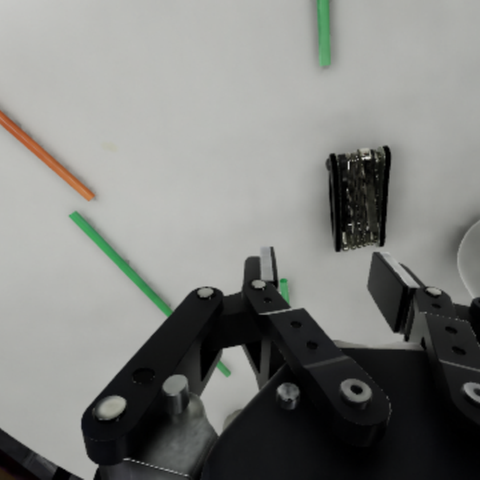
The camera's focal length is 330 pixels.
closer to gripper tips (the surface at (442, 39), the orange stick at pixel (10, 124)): The surface at (442, 39)
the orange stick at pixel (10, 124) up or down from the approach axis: Up
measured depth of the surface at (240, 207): 28.8 centimeters
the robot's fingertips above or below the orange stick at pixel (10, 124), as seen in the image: Below
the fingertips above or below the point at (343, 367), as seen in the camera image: Above
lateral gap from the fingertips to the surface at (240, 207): 4.6 centimeters to the left
